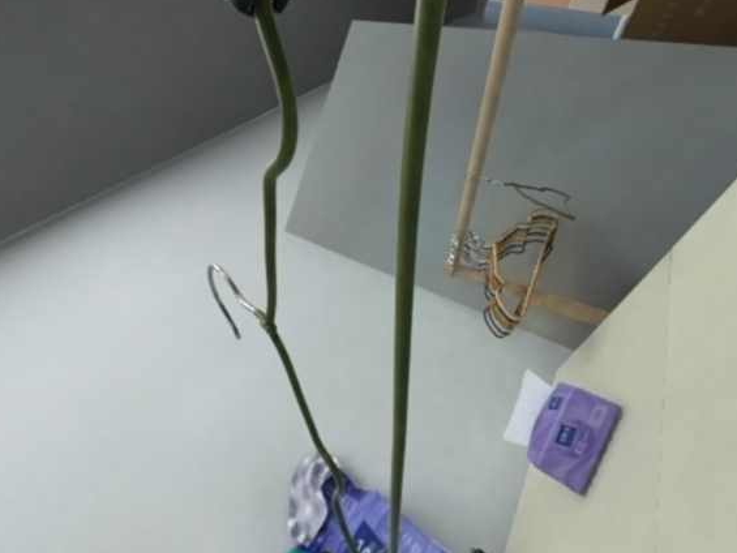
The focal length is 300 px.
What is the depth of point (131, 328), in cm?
89.6
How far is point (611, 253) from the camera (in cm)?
74.6
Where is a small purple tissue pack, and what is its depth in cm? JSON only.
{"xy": [544, 420], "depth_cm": 41.0}
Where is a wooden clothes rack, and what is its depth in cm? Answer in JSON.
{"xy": [511, 8], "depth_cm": 36.8}
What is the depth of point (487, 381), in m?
0.741
